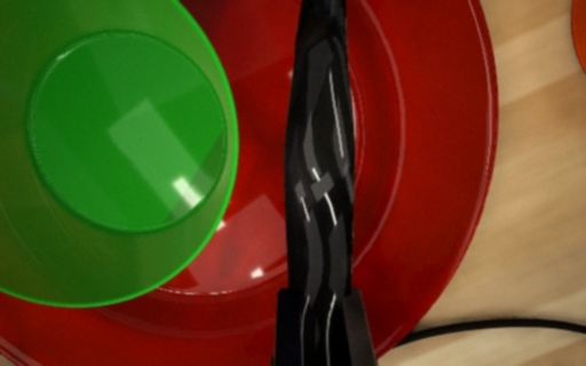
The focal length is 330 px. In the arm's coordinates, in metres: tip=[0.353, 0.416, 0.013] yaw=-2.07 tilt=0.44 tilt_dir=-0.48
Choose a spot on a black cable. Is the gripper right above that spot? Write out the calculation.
Black cable: at (450, 328)
Going straight down, the gripper lands at: (309, 246)
Gap right in the picture ≈ 0.071 m
Gap up in the picture ≈ -0.043 m
Picture right, in the arm's axes = (cos(yaw), sin(yaw)) = (cos(-2.07), sin(-2.07)) = (-0.479, -0.878)
Picture up, in the arm's axes = (-sin(yaw), cos(yaw)) = (0.878, -0.479)
Move = gap right · picture right + gap up · picture up = 0.071 · (-0.479, -0.878) + (-0.043) · (0.878, -0.479) = (-0.072, -0.042) m
Target = tip + move = (0.353, 0.416) + (-0.072, -0.042) = (0.281, 0.374) m
Length of the move = √((-0.072)² + (-0.042)²) = 0.083 m
Lined up (within 0.02 m)? 0.083 ≥ 0.02, so no
